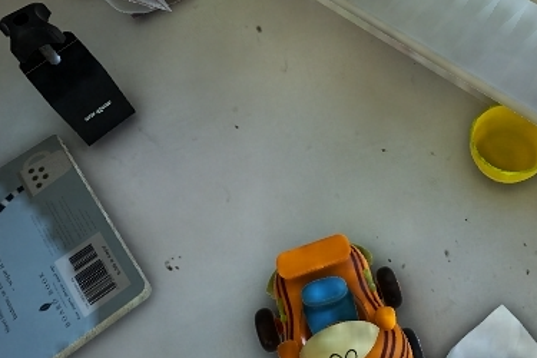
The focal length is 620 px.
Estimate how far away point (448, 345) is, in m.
0.417
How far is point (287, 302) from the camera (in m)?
0.391
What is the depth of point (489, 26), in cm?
45.6
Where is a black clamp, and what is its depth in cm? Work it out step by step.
Location: (59, 78)
Edge pixels: (38, 92), (87, 49)
Apparent size = √((87 − 38)² + (92 − 49)²) = 65 px
Physical size ≈ 4.6 cm
Distance from the camera = focal length × physical size ÷ apparent size = 620 × 4.6 ÷ 65 = 43.9 cm
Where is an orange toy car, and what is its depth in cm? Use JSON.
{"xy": [341, 335], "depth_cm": 35.8}
